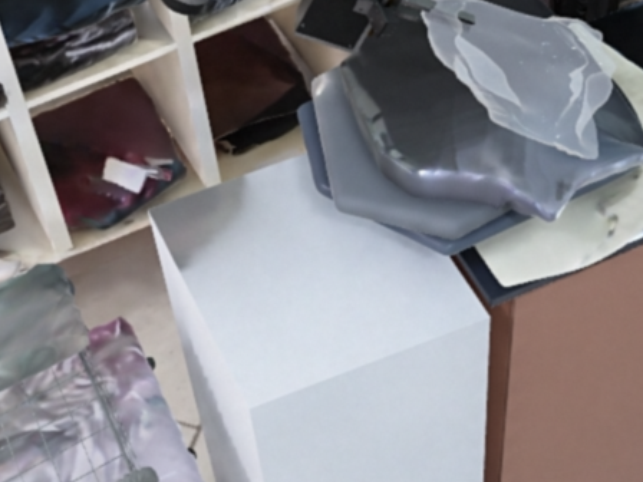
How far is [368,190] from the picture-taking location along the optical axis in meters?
1.690

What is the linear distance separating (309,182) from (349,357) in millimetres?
258

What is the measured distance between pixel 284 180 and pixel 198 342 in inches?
9.04

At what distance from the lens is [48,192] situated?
102.26 inches

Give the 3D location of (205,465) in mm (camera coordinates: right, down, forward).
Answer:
(-215, 415, 2746)

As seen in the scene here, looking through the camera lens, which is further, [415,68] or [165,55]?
[165,55]

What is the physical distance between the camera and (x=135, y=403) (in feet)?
6.189

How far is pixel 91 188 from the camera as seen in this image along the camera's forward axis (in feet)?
9.015

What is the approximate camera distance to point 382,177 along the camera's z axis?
1.701m

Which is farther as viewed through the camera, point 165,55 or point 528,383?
point 165,55

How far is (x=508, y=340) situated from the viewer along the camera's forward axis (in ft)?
5.792

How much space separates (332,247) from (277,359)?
0.546 ft

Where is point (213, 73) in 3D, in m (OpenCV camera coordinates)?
(-0.213, -0.329, 2.872)

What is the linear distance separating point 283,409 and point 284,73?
51.01 inches

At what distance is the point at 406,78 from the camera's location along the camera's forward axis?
5.734 ft

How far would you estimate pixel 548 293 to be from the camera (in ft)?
5.603

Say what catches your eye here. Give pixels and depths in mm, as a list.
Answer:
- clear plastic bag (527, 79): 1637 mm
